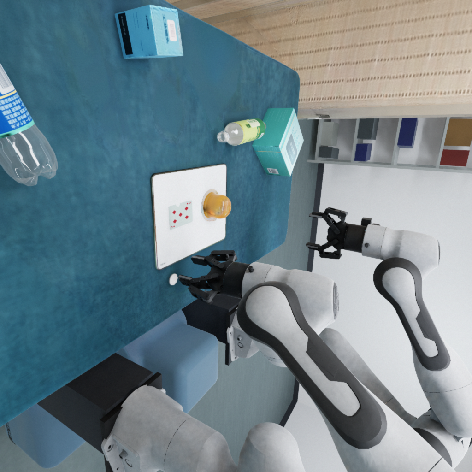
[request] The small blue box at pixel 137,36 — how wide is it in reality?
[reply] It measures about 103 millimeters.
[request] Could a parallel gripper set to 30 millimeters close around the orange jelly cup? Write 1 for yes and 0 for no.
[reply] 0
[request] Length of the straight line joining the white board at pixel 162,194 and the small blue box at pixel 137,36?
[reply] Around 295 millimeters, point to point.
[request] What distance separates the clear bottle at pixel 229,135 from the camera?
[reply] Roughly 819 millimeters.
